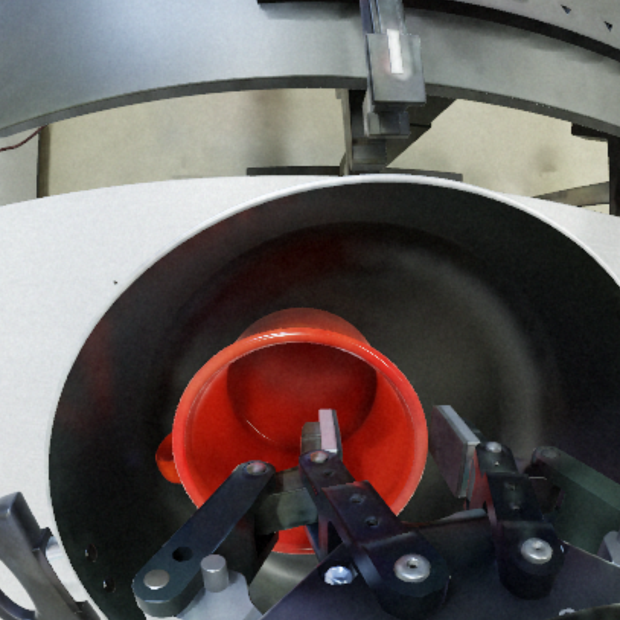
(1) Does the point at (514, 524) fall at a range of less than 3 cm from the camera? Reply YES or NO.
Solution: NO
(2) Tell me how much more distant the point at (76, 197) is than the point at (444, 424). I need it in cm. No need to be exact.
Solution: 6 cm
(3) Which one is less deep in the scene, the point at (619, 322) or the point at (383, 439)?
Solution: the point at (619, 322)
